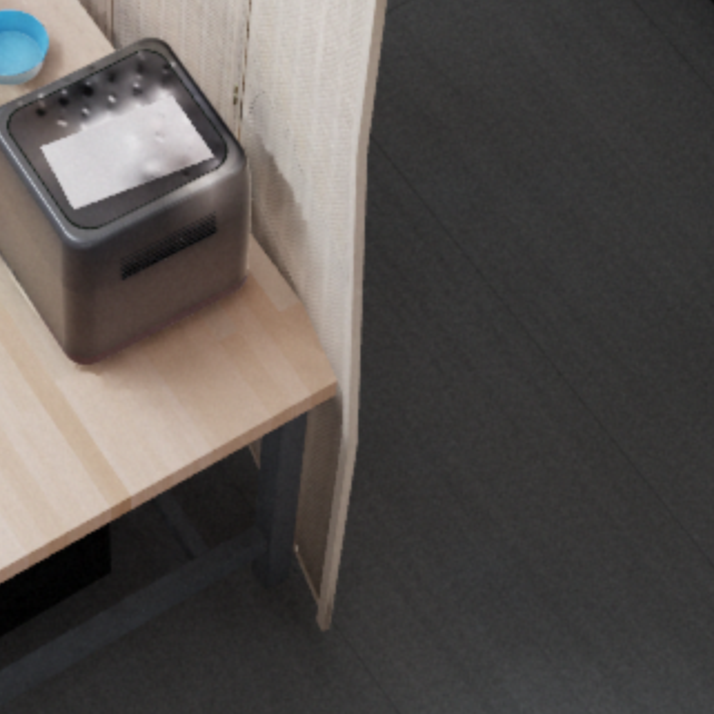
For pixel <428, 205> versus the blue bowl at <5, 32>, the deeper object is pixel <428, 205>.
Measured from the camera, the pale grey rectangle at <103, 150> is 11.8 feet away.
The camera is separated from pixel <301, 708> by 14.5 feet.
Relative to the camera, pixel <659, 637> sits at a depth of 14.8 feet.
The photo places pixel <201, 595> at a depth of 14.7 feet.
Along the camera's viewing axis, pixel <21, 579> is 14.0 feet out.
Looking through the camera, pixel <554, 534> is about 15.1 feet away.
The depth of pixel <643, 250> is 16.0 feet.
